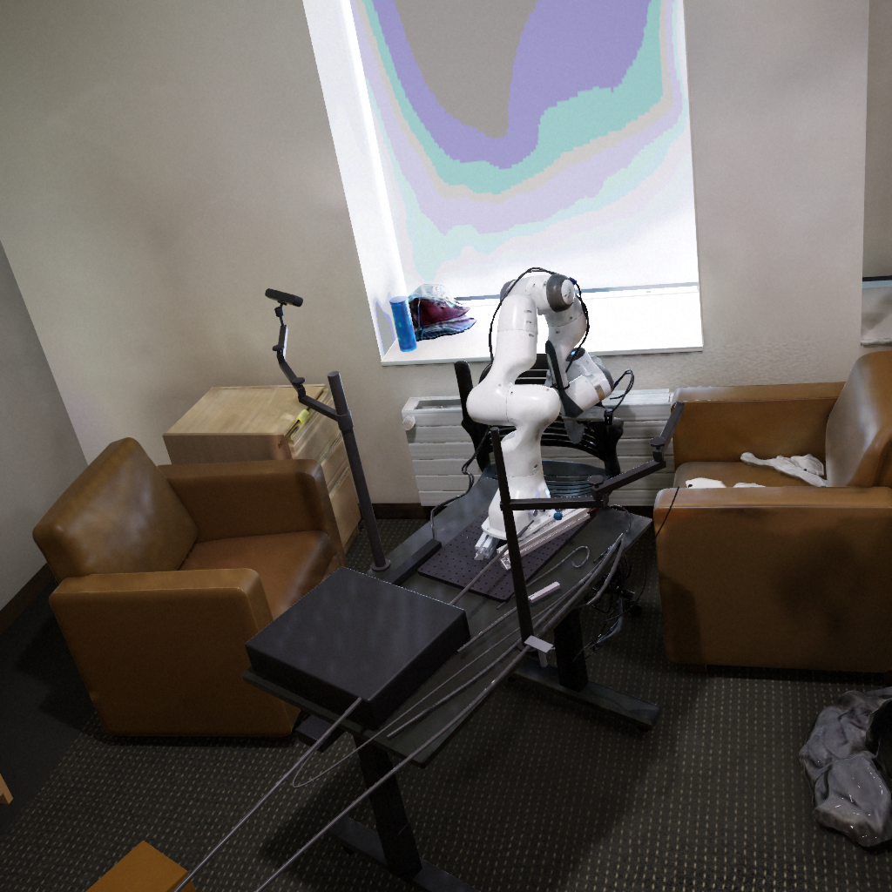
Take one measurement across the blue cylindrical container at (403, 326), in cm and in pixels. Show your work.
Actual size ≈ 22.6 cm
Edges: (398, 296), (408, 351)
Apparent size = √((408 - 398)² + (351 - 296)²) = 56 px
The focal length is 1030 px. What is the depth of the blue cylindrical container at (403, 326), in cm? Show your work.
Distance from the camera = focal length × actual size / apparent size = 1030 × 22.6 / 56 = 415.7 cm
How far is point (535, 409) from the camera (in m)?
2.672
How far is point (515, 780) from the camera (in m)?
3.096
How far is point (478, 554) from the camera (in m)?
2.812
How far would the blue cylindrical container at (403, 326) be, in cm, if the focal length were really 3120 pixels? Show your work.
Distance from the camera = focal length × actual size / apparent size = 3120 × 22.6 / 56 = 1259.1 cm
